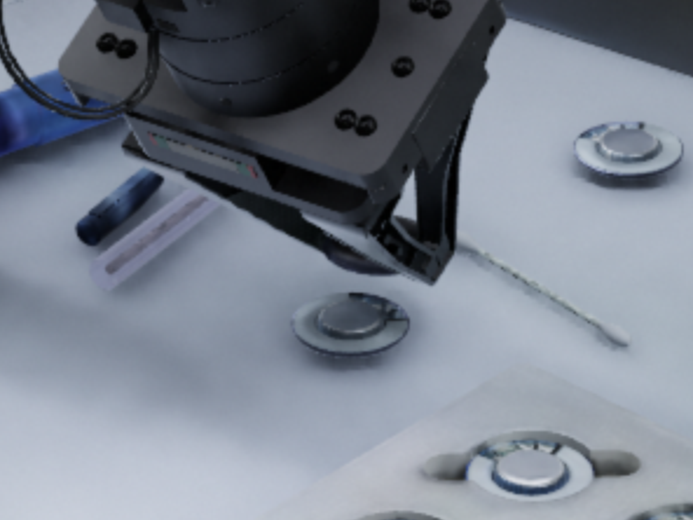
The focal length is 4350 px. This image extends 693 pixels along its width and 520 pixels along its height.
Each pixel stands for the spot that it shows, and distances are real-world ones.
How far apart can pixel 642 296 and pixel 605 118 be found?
103 millimetres

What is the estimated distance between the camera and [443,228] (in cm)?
116.6

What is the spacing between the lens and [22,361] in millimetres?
1178

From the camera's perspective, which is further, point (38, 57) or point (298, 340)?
point (38, 57)

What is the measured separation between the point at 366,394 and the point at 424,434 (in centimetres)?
7.9

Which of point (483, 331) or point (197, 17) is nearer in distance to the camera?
point (197, 17)

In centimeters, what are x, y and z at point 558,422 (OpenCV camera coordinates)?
(5.3, 4.1, 109.0)

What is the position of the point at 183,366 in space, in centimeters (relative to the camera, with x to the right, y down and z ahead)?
(-4.4, 2.9, 117.6)

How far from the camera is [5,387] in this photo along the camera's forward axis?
1167 mm

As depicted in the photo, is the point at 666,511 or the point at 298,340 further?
the point at 298,340

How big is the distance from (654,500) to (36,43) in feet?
1.149

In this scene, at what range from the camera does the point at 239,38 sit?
1.066m

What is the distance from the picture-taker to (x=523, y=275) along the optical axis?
1208 mm

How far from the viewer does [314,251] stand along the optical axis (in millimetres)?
1228

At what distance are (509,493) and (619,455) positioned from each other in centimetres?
3.2

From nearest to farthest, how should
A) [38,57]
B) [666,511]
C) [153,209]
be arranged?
[666,511] < [153,209] < [38,57]

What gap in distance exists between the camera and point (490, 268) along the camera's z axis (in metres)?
1.219

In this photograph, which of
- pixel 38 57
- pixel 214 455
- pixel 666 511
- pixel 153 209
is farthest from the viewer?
pixel 38 57

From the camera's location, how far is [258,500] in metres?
1.119

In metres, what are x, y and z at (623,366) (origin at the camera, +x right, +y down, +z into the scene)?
(0.075, 0.029, 1.174)

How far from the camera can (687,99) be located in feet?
4.277

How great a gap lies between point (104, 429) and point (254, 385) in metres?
0.045

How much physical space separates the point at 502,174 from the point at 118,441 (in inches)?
6.94
